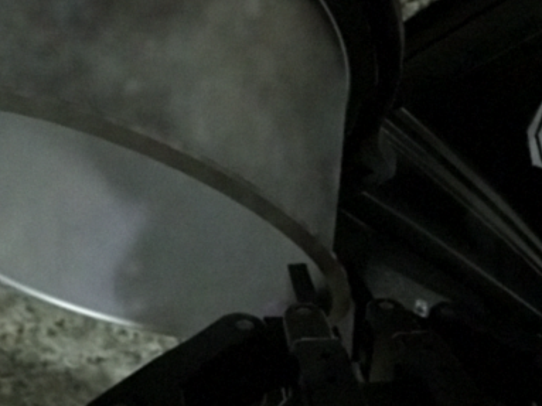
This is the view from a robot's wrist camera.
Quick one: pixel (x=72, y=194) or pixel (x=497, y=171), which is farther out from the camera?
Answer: pixel (x=497, y=171)
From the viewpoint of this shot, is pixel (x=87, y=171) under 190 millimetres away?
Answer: no
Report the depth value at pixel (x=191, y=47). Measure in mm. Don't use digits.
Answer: one hundred one millimetres
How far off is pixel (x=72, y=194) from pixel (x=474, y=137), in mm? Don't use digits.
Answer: three hundred forty-four millimetres
